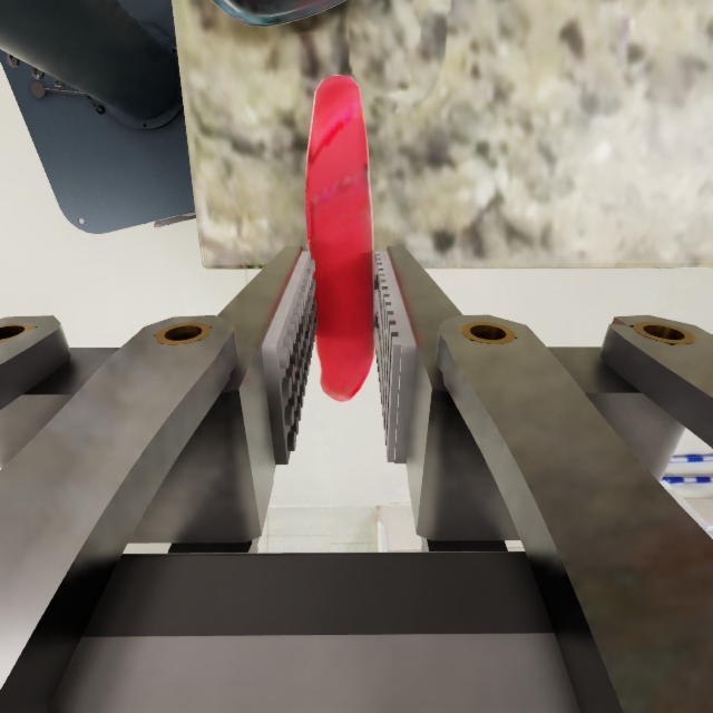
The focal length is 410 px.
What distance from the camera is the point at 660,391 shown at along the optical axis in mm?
41

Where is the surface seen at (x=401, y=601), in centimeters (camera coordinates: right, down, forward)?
(0.3, 1.4, 2.4)

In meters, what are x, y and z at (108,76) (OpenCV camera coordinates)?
(-0.390, -0.441, 0.647)

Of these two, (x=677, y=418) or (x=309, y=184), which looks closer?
(x=677, y=418)

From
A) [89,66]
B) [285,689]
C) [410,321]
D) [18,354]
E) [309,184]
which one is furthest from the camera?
[89,66]

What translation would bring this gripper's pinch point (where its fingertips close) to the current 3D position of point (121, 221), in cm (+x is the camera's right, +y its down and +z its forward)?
(-51.5, -28.3, 80.3)

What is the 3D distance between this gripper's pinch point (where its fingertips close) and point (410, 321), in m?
0.046

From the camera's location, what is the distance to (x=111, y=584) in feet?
0.083

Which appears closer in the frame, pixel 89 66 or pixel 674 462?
pixel 89 66

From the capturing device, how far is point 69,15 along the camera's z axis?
0.522m

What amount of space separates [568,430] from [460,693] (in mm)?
19

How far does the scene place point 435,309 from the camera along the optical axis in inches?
2.58

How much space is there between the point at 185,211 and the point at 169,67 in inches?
10.31

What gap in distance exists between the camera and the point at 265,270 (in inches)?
3.32

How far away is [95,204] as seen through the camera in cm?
89.8

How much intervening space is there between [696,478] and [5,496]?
1797mm

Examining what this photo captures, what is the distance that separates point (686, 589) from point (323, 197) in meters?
0.100

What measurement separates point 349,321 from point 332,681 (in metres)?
0.091

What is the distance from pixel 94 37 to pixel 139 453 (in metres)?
0.791

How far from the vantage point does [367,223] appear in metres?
0.105

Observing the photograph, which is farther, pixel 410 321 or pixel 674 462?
pixel 674 462

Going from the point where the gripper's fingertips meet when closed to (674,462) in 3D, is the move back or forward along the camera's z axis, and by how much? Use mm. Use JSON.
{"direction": "forward", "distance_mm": 1255}

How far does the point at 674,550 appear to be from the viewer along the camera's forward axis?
0.073ft

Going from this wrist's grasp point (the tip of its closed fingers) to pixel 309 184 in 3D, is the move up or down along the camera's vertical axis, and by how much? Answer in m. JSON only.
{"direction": "up", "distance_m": 0.028}

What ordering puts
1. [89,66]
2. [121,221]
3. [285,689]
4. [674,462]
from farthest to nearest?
[674,462] > [121,221] > [89,66] > [285,689]

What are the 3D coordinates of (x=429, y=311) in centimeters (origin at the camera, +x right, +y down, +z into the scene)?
(1.1, -0.7, 6.5)

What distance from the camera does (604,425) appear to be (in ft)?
0.105
